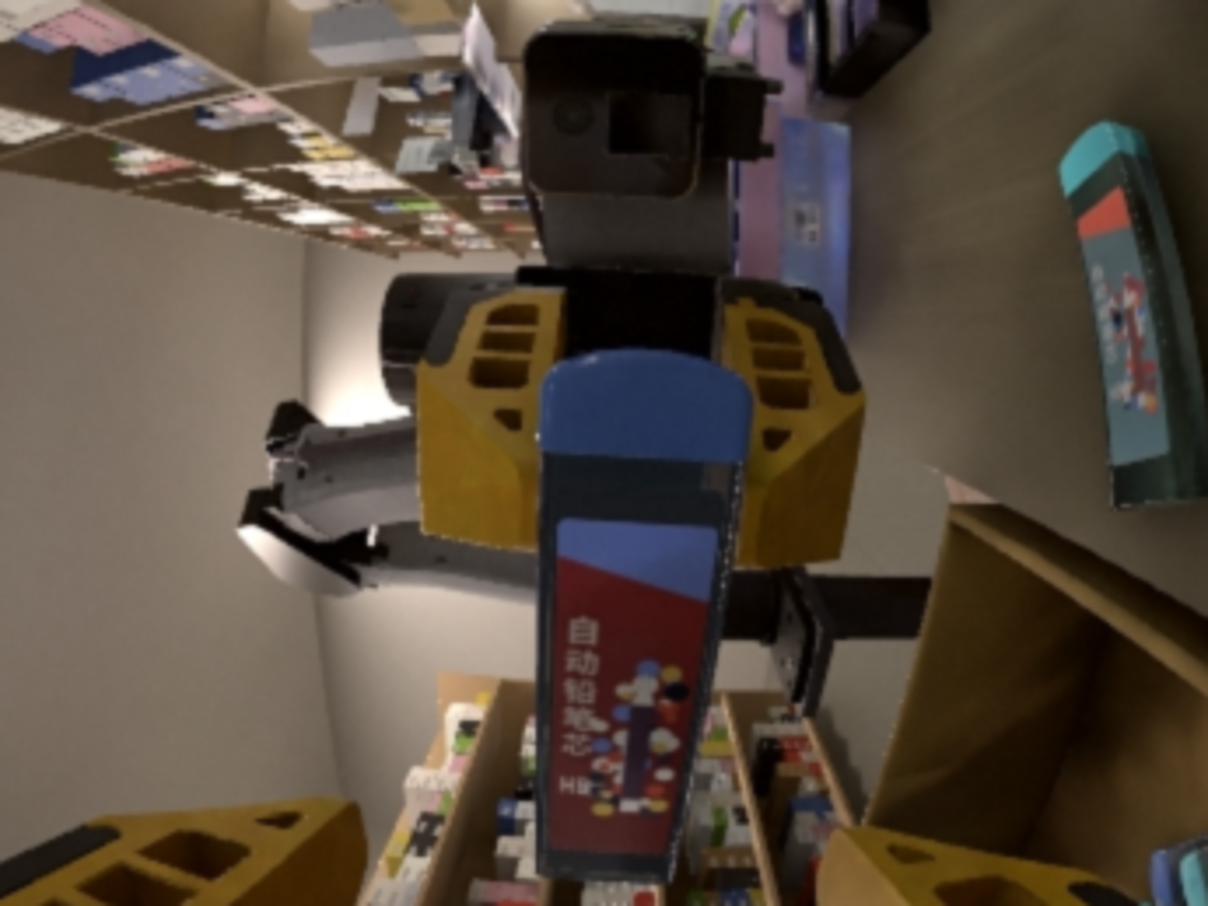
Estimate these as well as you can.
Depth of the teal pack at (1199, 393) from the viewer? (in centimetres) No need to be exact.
12 cm
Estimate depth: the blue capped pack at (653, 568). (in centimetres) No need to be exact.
10 cm
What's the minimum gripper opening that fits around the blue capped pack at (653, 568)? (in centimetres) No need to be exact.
3 cm
